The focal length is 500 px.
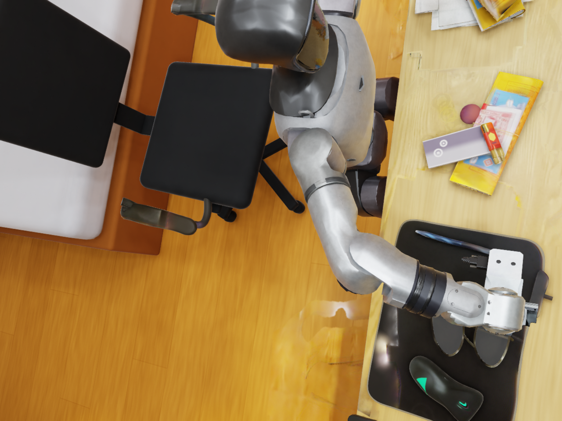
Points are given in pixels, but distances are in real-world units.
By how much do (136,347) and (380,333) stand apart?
1.50m

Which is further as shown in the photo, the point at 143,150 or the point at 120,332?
the point at 120,332

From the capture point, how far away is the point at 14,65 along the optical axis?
129.1cm

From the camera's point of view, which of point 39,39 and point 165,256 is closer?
point 39,39

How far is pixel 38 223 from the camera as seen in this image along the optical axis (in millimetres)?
1853

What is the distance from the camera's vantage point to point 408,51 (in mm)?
1031

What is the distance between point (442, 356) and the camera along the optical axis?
36.02 inches

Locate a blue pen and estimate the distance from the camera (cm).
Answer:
(463, 244), 91.9 cm

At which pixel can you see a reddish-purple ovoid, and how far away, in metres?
[467,114], 0.949 metres

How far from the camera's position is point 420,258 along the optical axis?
957 millimetres

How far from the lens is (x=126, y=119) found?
1.71 m

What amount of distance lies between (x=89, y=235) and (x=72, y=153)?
46.8 cm

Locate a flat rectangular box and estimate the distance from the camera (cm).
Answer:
(469, 146), 92.9 cm

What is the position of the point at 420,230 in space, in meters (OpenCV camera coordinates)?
(0.266, 0.039, 0.959)

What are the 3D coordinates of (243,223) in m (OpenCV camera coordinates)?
(-0.150, 0.052, 2.032)

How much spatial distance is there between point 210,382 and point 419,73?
1.47m

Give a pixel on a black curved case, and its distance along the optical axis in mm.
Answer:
(465,408), 862 mm

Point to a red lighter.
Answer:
[489,127]

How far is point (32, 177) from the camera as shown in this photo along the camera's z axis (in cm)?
189.9

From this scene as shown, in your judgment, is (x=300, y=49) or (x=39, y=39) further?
(x=39, y=39)

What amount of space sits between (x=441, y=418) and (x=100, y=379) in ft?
5.75

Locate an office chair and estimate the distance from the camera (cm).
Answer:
[188,144], 160.2 cm

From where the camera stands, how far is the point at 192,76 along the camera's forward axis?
5.367 ft
